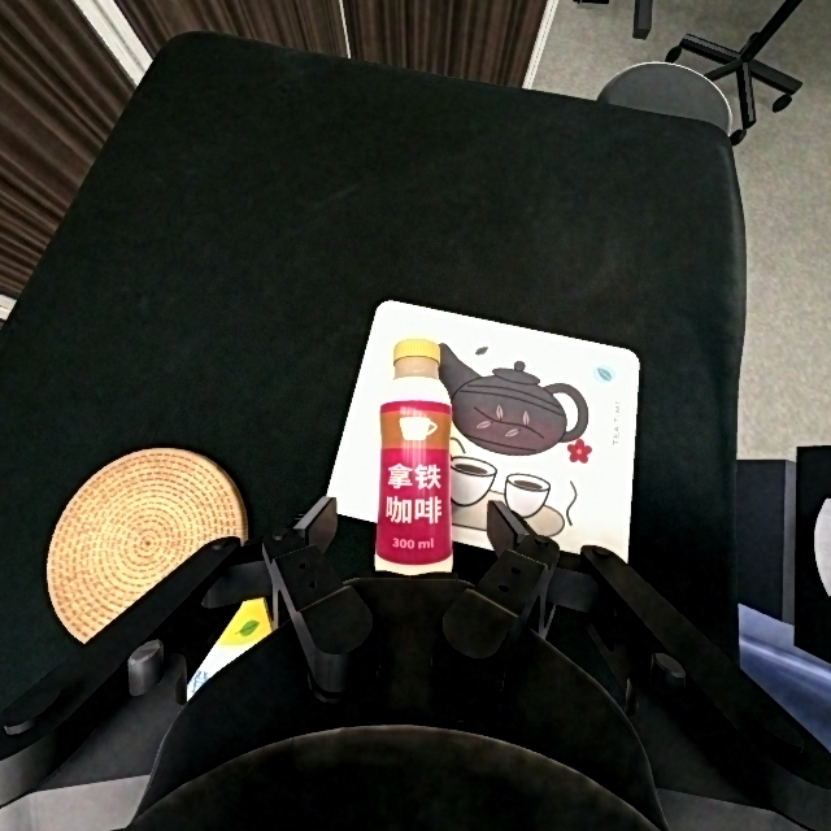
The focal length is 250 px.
- Tell me how far into the scene the magenta latte bottle near 403,448 sits, measured from the camera. Answer in a sentence.
- The camera depth at the magenta latte bottle near 403,448 is 0.170 m.
- So if I just push forward from here, do I pass within 0.02 m of the magenta latte bottle near 403,448? Reply YES or NO.
- NO.
- What is the Euclidean distance from the gripper fingertips to the point at 507,334? Answer in a sentence.
- Measured from the fingertips, the point at 507,334 is 0.192 m away.
- What's the depth to the point at 632,564? Answer in a sentence.
- The camera is separated from the point at 632,564 by 0.212 m.
- Which way is the point at 632,564 from the fingertips, left or right, and how far? Answer in a sentence.
- In the left-right direction, the point at 632,564 is displaced from the claw by 0.189 m to the right.
- can u tell if the point at 277,499 is left or right of gripper
Answer in a sentence.
- Horizontally, the point at 277,499 is offset from the gripper to the left.
- How far in the gripper's pointing direction does the point at 277,499 lie beyond the fingertips? Answer in a sentence.
- The fingertips would draw level with the point at 277,499 after a forward move of 0.071 m.
